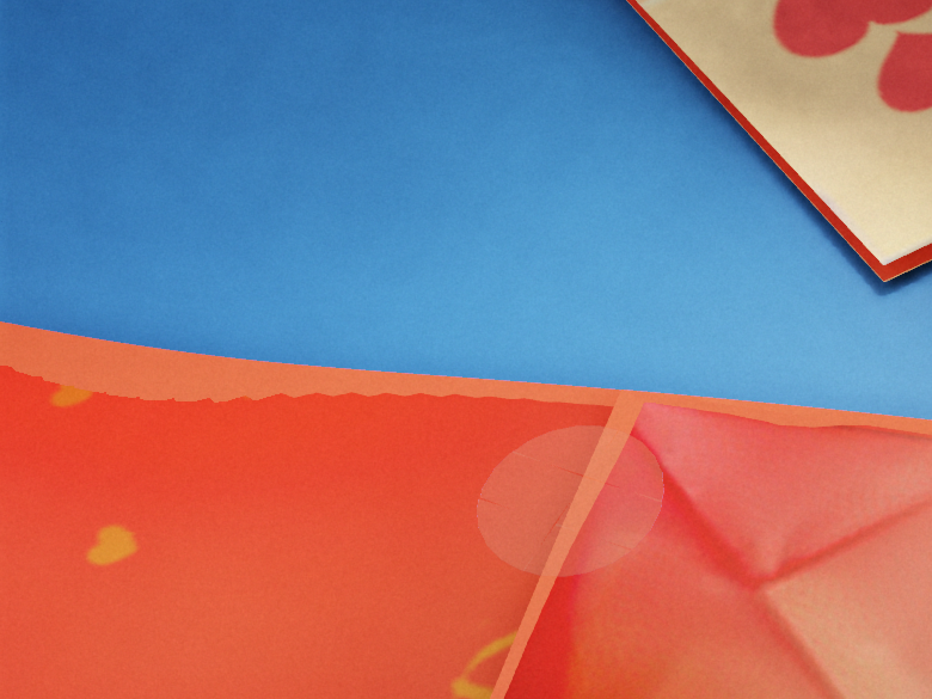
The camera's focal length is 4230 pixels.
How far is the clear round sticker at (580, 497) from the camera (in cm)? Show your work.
Physical span ~ 2.3 cm
Endpoints: (484, 538), (658, 464)
Span in the image = sqrt((658 - 484)**2 + (538 - 464)**2) = 189 px
Depth = focal length * physical span / span in the image = 4230 * 2.3 / 189 = 51.5 cm
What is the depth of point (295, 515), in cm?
54.2
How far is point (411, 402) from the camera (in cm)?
55.1
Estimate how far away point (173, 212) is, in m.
0.597
